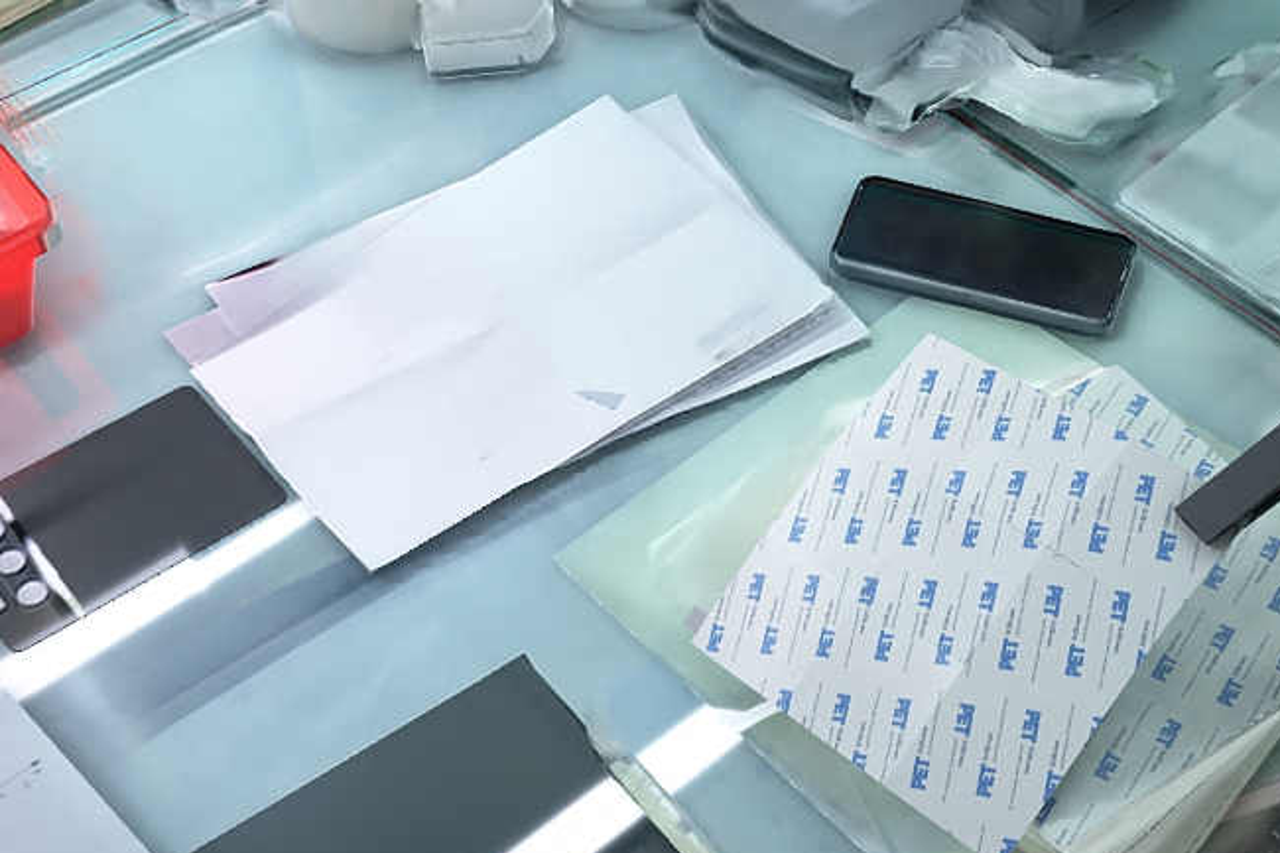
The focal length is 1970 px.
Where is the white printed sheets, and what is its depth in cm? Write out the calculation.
Location: (883, 505)
Edge pixels: (837, 751), (1080, 409)
Apparent span = √((1080 - 837)² + (751 - 409)²) = 420 px
Actual span ≈ 18.1 cm
Distance from the camera = focal length · actual span / apparent span = 1970 · 18.1 / 420 = 84.9 cm
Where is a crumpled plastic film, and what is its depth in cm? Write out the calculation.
Location: (1091, 101)
Edge pixels: (894, 68), (1147, 82)
Apparent span = √((1147 - 894)² + (82 - 68)²) = 253 px
Actual span ≈ 15.2 cm
Distance from the camera = focal length · actual span / apparent span = 1970 · 15.2 / 253 = 118.4 cm
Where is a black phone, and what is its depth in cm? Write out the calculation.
Location: (1048, 251)
Edge pixels: (841, 223), (1124, 291)
Apparent span = √((1124 - 841)² + (291 - 223)²) = 291 px
Actual span ≈ 16.0 cm
Distance from the camera = focal length · actual span / apparent span = 1970 · 16.0 / 291 = 108.3 cm
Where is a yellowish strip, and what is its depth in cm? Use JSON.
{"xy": [668, 806], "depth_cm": 87.1}
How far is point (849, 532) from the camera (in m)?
0.870
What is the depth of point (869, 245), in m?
1.087
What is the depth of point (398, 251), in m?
1.074
